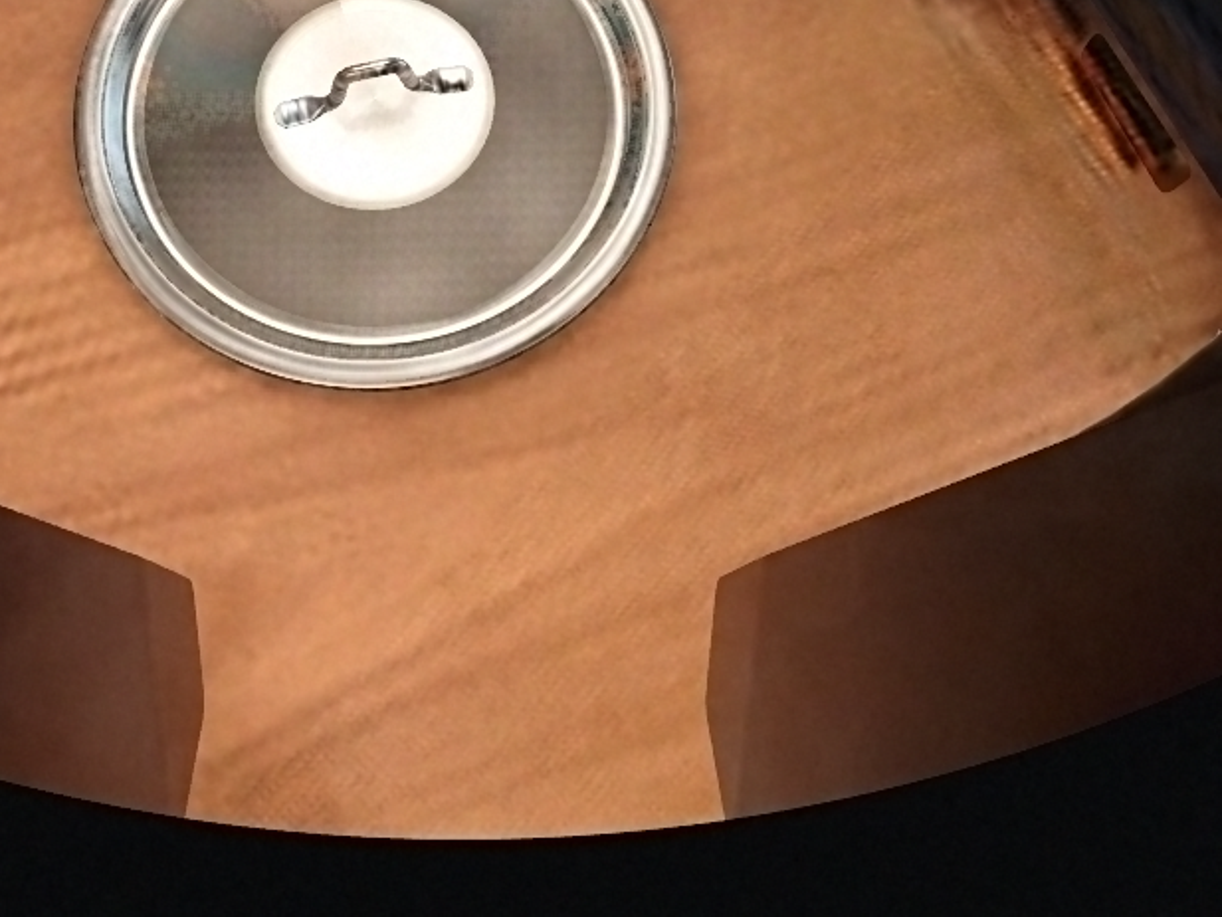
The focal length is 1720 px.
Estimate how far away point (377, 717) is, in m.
0.258
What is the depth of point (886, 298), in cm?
27.9
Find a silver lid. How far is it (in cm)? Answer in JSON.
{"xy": [278, 157], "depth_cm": 28.3}
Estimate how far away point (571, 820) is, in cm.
25.3
